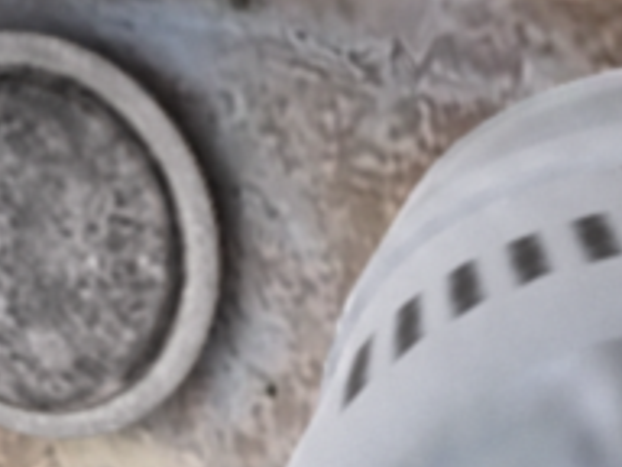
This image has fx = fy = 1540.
Checking: how far is the point at <400, 89> from my camera right now?
Answer: 12.3 inches
depth of the point at <438, 403>
Answer: 3.3 inches
Quick one: depth of the point at <296, 196>?
Answer: 13.5 inches
I want to know how far the point at <186, 449> is from the camera.
Answer: 14.6 inches
Find the distance between the point at <4, 72> and the camera.
Answer: 13.9 inches
Give me the range from the camera to the point at <581, 452>.
Answer: 2.8 inches
